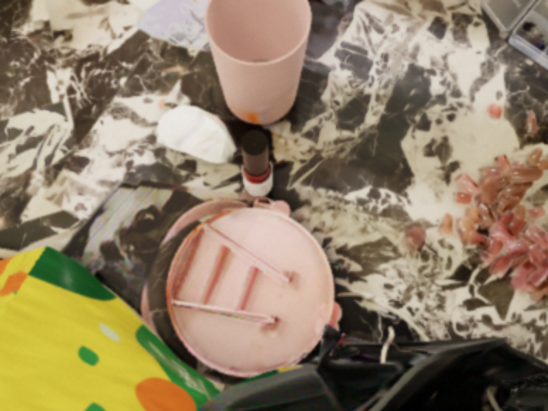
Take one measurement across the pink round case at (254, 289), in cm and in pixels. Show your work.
Physical size ~ 13.9 cm
Edges: (171, 321), (328, 261)
Size in the image = sqrt((328 - 171)**2 + (321 - 261)**2) = 168 px
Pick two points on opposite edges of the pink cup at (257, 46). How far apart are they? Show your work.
Physical size ~ 7.5 cm
Edges: (207, 37), (304, 56)
Size in the image = sqrt((304 - 207)**2 + (56 - 37)**2) = 99 px
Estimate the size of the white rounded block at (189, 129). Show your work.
Physical size ~ 7.1 cm
Edges: (159, 119), (234, 145)
Size in the image = sqrt((234 - 159)**2 + (145 - 119)**2) = 79 px
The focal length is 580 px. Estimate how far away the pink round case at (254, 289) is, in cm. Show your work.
Distance = focal length * physical size / size in the image = 580 * 13.9 / 168 = 48.0 cm
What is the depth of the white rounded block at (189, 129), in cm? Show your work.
Distance = focal length * physical size / size in the image = 580 * 7.1 / 79 = 52.1 cm
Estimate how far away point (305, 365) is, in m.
0.43
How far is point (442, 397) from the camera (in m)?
0.44
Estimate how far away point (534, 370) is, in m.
0.41
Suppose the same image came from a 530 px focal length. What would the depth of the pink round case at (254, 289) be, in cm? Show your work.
Distance = focal length * physical size / size in the image = 530 * 13.9 / 168 = 43.9 cm
